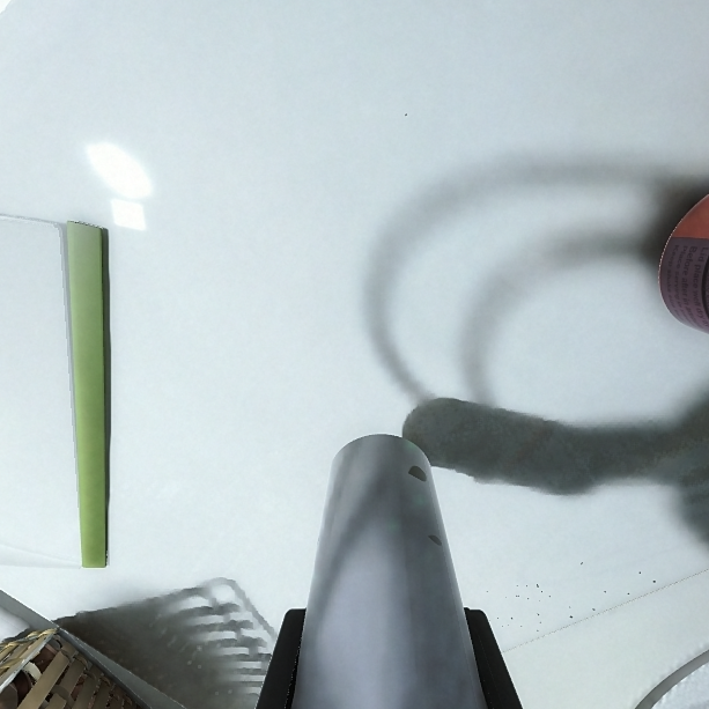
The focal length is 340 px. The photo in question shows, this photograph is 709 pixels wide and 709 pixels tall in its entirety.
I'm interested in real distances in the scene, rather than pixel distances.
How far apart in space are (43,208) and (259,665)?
310 mm

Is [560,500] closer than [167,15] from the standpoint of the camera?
No

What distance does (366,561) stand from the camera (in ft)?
0.278

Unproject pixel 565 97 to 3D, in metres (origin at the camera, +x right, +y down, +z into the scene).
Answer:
(0.081, -0.098, 0.123)

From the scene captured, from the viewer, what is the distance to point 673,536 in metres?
0.194

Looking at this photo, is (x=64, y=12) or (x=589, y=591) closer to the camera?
(x=64, y=12)

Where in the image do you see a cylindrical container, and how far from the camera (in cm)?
(396, 674), 6.3 cm

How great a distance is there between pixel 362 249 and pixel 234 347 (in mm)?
78

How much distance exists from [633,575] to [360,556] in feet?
0.753

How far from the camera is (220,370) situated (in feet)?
0.575

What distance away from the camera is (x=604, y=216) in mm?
136

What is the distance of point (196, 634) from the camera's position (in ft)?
0.816

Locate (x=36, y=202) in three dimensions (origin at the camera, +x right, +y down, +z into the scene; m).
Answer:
(-0.132, -0.064, 0.152)

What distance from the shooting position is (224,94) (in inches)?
5.19

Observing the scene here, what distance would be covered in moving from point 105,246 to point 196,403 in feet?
0.266

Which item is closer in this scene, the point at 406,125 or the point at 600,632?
the point at 406,125

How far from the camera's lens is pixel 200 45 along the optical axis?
12.7cm

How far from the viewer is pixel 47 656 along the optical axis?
8.92 inches
